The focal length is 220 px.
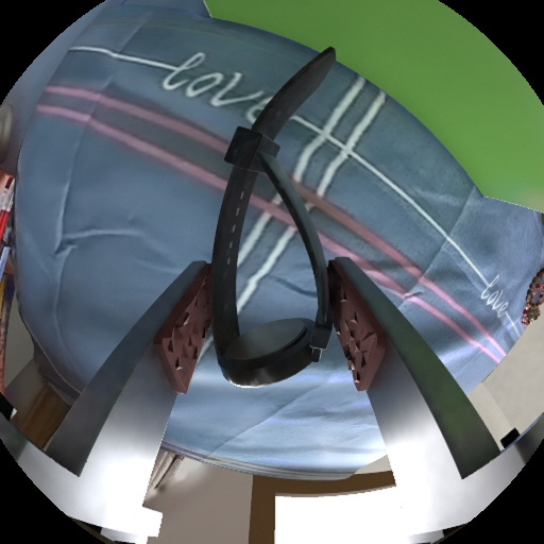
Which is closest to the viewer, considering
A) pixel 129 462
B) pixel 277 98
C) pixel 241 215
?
pixel 129 462

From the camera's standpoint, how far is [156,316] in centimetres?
4.1

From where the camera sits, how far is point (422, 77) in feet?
0.163

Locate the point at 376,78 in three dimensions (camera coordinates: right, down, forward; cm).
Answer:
(5.2, -9.6, 7.0)

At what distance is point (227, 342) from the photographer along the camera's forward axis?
77 millimetres

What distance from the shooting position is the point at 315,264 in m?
0.055

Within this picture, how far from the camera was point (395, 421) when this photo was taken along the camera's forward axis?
0.087 ft

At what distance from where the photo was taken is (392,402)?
2.9cm

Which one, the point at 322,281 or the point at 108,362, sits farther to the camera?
the point at 322,281

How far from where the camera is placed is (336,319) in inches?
2.38

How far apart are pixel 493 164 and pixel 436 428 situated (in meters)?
0.129

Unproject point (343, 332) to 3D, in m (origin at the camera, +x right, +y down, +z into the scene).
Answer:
(0.018, 0.015, 0.053)

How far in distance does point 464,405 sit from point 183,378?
0.168 feet

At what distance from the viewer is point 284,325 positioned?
0.079m

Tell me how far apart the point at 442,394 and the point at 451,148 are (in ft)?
0.438

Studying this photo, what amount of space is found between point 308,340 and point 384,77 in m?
0.122

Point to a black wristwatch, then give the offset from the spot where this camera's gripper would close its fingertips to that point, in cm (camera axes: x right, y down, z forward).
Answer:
[303, 344], offset (0.9, 1.7, -1.2)
